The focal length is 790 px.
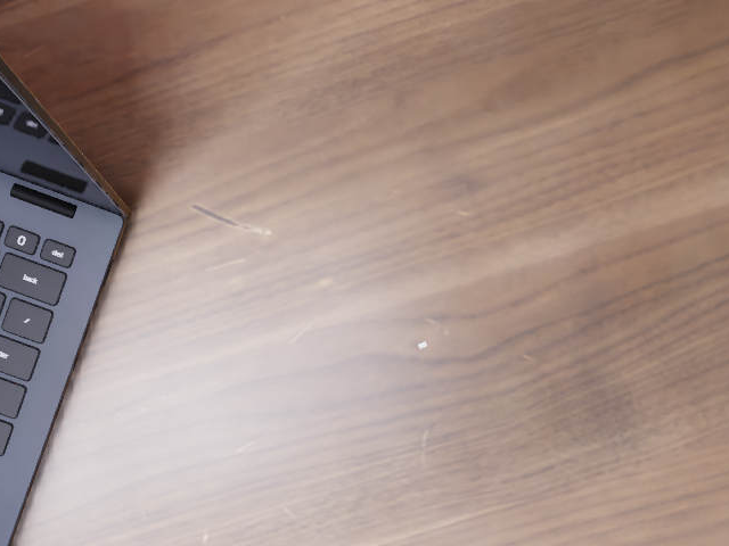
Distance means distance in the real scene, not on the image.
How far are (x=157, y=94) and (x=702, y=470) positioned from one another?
0.308m

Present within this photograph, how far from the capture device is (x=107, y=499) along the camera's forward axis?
0.366 metres

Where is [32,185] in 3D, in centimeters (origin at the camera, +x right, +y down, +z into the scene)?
(-14.9, -3.9, 35.0)

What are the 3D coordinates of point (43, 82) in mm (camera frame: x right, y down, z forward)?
(-147, -87, 359)

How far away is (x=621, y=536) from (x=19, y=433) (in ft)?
0.926

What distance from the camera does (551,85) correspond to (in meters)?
0.367

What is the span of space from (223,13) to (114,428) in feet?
0.651

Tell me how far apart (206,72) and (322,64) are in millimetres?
53

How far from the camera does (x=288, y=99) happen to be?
36.3 centimetres

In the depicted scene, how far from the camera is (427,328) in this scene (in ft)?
1.211

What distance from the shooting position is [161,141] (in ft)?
1.187

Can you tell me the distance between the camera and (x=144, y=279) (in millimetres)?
364

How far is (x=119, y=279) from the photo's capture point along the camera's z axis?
363 millimetres

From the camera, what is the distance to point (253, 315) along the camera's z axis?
366 millimetres

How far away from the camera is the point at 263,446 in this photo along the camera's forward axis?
0.368 metres

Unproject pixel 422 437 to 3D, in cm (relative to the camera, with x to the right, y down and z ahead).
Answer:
(2.7, 7.7, 37.1)

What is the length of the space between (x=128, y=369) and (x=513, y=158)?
20.3cm

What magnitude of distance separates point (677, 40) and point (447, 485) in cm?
23.2
